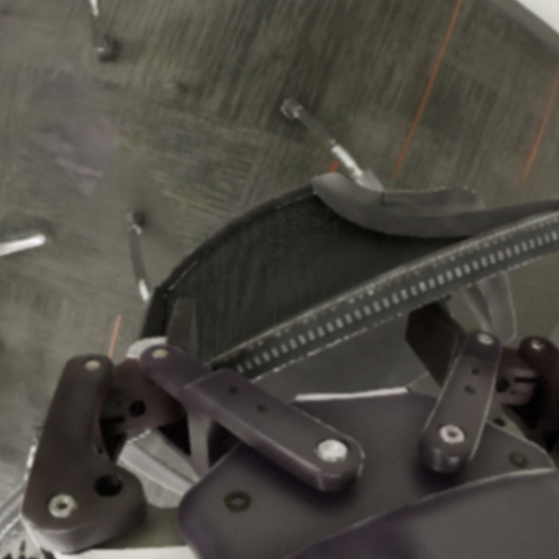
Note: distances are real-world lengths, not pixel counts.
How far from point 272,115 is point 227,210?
269 millimetres

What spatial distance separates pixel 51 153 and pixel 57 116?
0.10 metres

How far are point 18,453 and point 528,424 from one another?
5.569ft

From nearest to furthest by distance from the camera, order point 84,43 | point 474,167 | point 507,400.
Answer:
1. point 507,400
2. point 84,43
3. point 474,167

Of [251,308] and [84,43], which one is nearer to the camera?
[251,308]

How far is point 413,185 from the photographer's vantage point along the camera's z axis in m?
1.09

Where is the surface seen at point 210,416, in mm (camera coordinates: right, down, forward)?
(-15, 30, 87)

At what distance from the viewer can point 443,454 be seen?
71mm

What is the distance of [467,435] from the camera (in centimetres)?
7.4

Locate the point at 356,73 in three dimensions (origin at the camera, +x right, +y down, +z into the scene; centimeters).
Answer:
(20.1, -52.4, 95.5)

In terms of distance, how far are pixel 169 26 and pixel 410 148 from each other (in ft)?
2.31

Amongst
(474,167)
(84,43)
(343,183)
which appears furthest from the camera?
(474,167)

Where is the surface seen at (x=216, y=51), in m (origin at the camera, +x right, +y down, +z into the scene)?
(-0.149, -0.555, 0.892)

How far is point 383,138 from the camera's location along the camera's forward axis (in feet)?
3.37

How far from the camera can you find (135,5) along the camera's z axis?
2.674 feet

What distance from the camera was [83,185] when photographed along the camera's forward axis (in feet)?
3.17

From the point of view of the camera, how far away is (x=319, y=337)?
13.1 centimetres

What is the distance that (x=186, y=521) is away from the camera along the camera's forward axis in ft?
0.20

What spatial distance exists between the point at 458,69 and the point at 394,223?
2.898 ft

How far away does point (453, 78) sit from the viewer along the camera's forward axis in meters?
0.98

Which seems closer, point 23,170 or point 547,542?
point 547,542

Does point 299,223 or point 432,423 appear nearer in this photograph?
point 432,423
